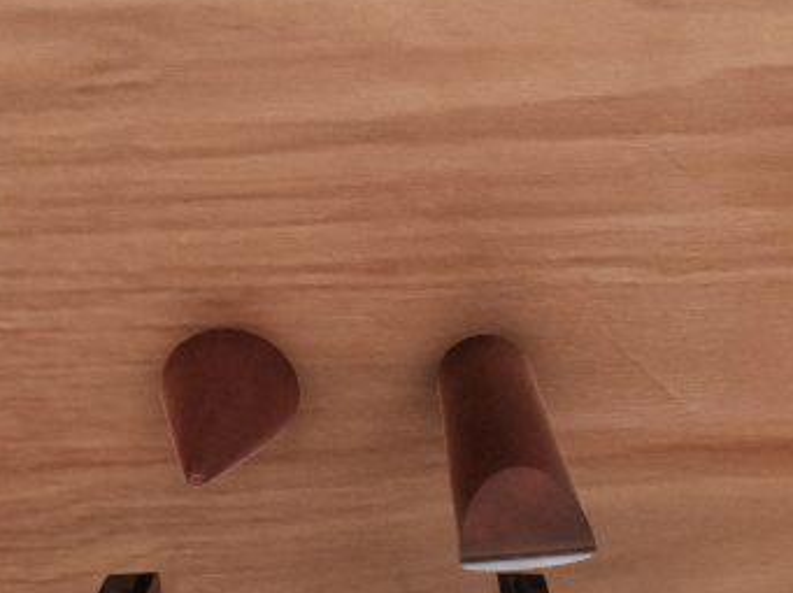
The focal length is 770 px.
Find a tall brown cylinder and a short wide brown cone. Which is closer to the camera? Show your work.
Tall brown cylinder: at (491, 438), depth ≈ 16.8 cm
Short wide brown cone: at (226, 412), depth ≈ 19.5 cm
Comparison: 16.8 < 19.5
Answer: tall brown cylinder
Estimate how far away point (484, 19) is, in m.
0.186
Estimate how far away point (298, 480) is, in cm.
23.5
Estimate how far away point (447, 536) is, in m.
0.242
